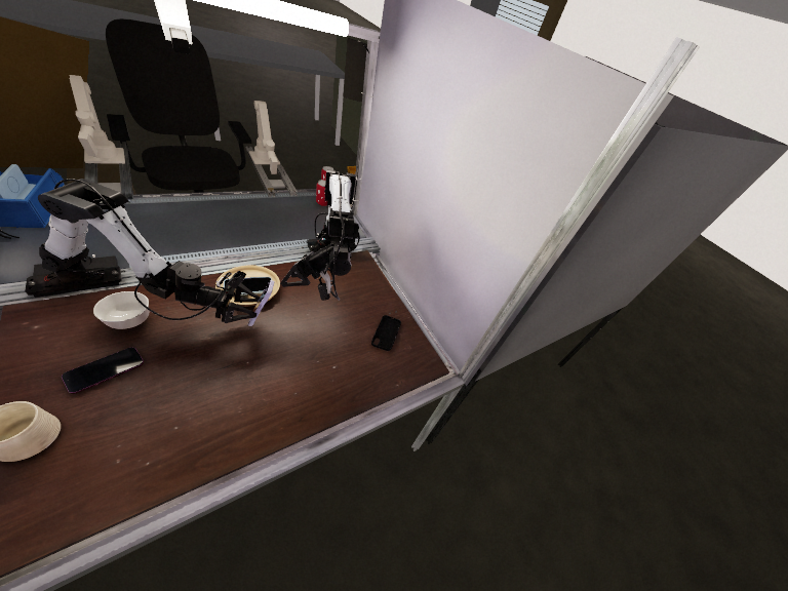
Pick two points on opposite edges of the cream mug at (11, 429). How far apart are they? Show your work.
Physical span ≈ 12.3 cm
Opposite edges: (2, 405), (23, 459)
Span in pixels = √((23 - 2)² + (459 - 405)²) = 58 px
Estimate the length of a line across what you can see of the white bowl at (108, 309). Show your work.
Physical span ≈ 12.0 cm
Opposite edges: (108, 295), (133, 327)
Span in pixels = √((133 - 108)² + (327 - 295)²) = 41 px
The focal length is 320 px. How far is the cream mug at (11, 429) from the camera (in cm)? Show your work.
Depth = focal length × physical span / span in pixels = 320 × 12.3 / 58 = 67.9 cm
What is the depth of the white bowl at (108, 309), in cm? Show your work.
Depth = focal length × physical span / span in pixels = 320 × 12.0 / 41 = 93.7 cm
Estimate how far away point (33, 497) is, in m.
0.654
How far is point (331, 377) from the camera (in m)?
1.016
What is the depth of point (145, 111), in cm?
190.3
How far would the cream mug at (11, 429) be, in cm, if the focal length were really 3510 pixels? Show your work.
Depth = focal length × physical span / span in pixels = 3510 × 12.3 / 58 = 744.4 cm
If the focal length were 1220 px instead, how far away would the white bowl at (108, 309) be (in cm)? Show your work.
Depth = focal length × physical span / span in pixels = 1220 × 12.0 / 41 = 357.1 cm
